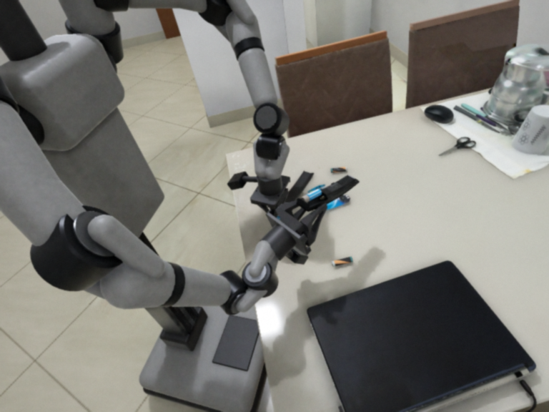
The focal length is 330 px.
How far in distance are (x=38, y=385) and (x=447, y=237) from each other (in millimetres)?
1830

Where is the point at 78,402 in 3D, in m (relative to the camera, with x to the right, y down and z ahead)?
(-0.857, 0.857, 1.449)

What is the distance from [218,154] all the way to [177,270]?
2170 mm

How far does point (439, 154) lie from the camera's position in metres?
1.011

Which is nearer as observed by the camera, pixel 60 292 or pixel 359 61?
pixel 359 61

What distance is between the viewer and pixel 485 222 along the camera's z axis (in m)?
0.825

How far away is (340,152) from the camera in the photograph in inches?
43.01

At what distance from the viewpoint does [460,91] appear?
130.8 centimetres

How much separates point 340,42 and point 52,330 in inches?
75.48

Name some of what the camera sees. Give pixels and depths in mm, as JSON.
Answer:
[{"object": "upturned white cup", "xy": [533, 130], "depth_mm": 918}, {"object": "black computer mouse", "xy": [429, 111], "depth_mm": 1127}, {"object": "black laptop", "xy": [450, 354], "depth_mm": 604}, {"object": "white towel", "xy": [493, 144], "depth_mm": 1010}, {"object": "black remote control", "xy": [336, 190], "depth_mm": 691}]

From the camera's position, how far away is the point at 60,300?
1.834 meters

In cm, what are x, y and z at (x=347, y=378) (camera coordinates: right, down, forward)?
(13.3, 31.2, 60.2)

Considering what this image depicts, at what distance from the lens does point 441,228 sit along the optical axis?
0.830 meters

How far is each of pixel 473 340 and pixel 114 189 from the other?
0.761 metres

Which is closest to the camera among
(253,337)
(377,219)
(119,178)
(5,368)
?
(119,178)

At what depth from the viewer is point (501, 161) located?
95.6cm

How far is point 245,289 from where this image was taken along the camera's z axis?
1.954ft

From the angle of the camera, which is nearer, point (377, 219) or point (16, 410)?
point (377, 219)
